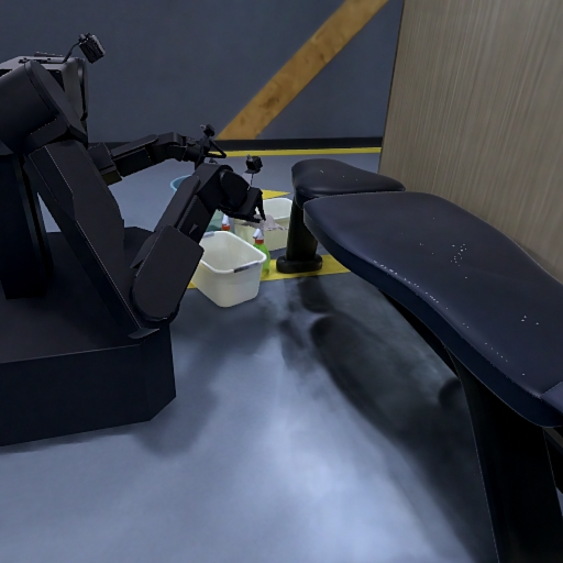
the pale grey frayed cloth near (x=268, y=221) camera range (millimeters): 1086
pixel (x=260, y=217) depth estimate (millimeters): 1065
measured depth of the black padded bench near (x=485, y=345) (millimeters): 607
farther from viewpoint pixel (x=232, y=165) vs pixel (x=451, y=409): pixel (x=232, y=165)
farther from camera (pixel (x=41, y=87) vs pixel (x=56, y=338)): pixel (x=56, y=338)
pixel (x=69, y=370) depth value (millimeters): 887
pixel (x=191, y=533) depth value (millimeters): 823
